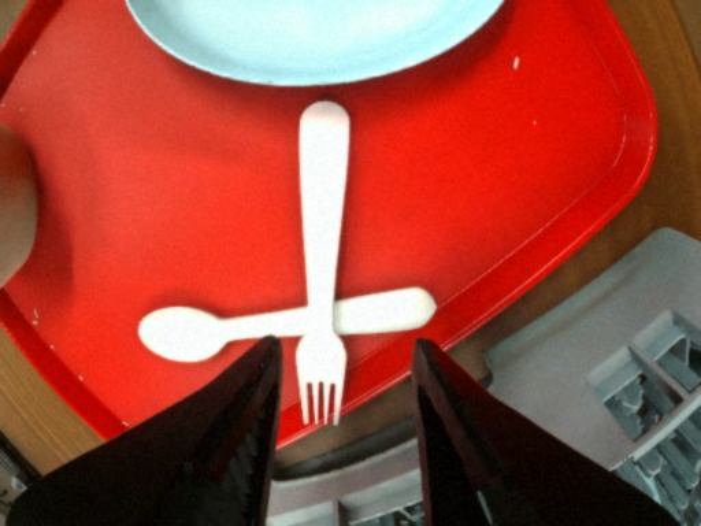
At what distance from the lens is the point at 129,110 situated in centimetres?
13.8

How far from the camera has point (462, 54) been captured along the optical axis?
134 mm

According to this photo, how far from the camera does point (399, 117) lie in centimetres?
14.4

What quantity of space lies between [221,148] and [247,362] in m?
0.11

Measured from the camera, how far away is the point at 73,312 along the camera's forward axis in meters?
0.17

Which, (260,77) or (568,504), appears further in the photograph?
(260,77)

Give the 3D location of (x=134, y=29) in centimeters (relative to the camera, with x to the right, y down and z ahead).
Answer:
(-10.7, -11.6, 12.4)

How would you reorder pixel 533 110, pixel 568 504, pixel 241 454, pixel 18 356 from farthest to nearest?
pixel 18 356 → pixel 533 110 → pixel 241 454 → pixel 568 504

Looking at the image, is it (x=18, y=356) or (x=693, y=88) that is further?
(x=18, y=356)

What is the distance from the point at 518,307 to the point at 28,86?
0.32 metres

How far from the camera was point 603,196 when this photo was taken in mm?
148

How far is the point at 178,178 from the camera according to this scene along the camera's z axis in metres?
0.15

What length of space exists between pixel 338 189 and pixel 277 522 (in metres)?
0.19

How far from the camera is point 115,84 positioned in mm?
133

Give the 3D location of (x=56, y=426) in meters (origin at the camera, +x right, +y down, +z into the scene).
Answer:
(-0.269, 0.150, 0.216)

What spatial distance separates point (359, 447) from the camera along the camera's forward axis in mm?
202

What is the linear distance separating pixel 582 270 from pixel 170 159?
23.0 centimetres
